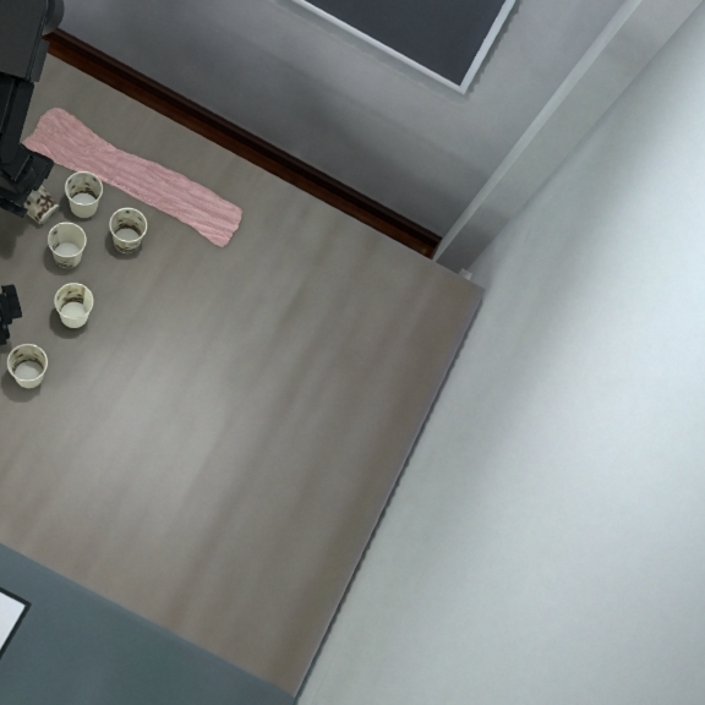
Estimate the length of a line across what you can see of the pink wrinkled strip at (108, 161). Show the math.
True span ≈ 49.1 cm
Endpoints: (37, 124), (236, 228)
Span in pixels = √((236 − 37)² + (228 − 124)²) = 225 px
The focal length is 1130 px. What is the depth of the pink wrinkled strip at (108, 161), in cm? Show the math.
Depth = focal length × true span / span in pixels = 1130 × 49.1 / 225 = 246.6 cm
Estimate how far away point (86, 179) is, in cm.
241.4
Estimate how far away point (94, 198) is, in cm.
246.6
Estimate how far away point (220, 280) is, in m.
2.471
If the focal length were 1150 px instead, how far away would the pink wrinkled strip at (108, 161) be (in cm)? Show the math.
Depth = focal length × true span / span in pixels = 1150 × 49.1 / 225 = 251.0 cm
